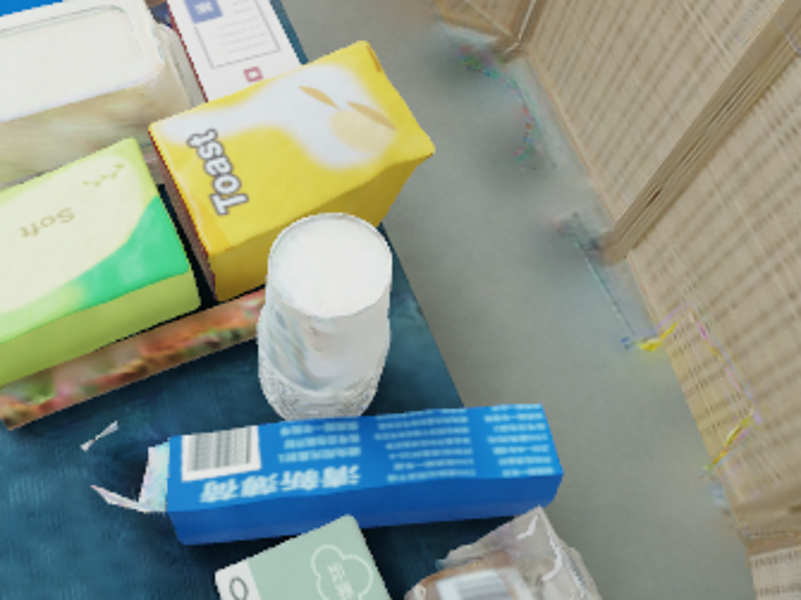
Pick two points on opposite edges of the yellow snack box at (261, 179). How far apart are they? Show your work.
True size ≈ 15.4 cm
Endpoints: (177, 217), (410, 113)
Size in pixels = √((410 - 177)² + (217 - 113)²) = 255 px
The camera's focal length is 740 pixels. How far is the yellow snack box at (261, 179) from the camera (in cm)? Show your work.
Depth = focal length · true size / size in pixels = 740 · 15.4 / 255 = 44.7 cm
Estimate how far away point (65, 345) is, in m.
0.42
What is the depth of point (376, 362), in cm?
37.8
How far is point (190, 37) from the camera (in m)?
0.52
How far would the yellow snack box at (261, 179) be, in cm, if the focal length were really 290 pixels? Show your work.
Depth = focal length · true size / size in pixels = 290 · 15.4 / 255 = 17.5 cm
